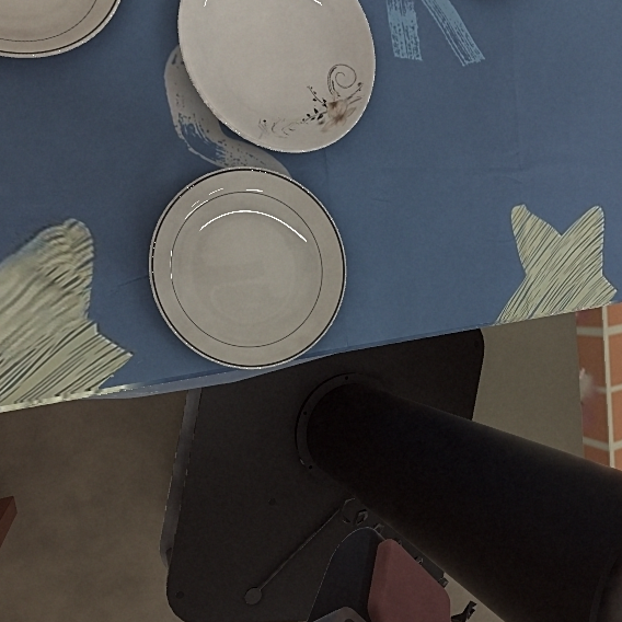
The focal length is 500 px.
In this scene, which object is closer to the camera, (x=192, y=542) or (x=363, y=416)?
(x=363, y=416)

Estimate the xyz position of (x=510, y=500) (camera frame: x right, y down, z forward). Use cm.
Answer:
(17.1, 16.3, 41.7)

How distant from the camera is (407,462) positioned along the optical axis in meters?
0.558

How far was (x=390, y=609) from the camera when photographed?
0.309ft

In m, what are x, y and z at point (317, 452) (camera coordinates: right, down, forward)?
(0.010, 0.230, 0.797)

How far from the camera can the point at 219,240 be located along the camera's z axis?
0.446m

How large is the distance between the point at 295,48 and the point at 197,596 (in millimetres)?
786

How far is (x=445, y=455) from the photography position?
520 mm

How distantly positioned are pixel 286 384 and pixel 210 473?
0.186m

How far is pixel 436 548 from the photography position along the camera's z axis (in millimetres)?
490

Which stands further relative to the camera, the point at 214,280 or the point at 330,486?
the point at 330,486

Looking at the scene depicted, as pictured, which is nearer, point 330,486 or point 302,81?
point 302,81

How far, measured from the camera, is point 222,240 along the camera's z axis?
448 mm

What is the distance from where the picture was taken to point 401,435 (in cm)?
60.2

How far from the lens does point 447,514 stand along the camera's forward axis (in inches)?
18.58

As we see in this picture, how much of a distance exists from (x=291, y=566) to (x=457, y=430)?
469mm

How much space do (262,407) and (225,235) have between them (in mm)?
439
